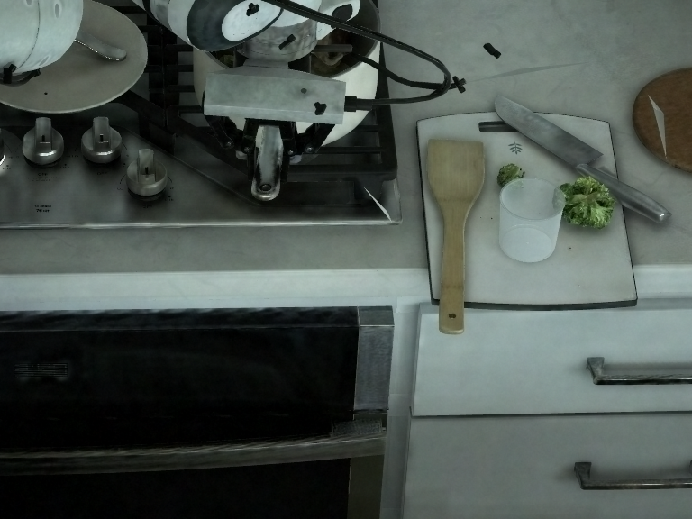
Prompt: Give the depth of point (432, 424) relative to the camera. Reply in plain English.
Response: Roughly 349 centimetres from the viewpoint.

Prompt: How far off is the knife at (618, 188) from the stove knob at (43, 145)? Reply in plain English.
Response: Roughly 61 centimetres in a straight line.

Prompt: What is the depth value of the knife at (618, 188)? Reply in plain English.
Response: Looks like 337 centimetres.

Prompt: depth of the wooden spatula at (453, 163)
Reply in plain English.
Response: Around 340 centimetres.

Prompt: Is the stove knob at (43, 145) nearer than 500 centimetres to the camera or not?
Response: Yes.

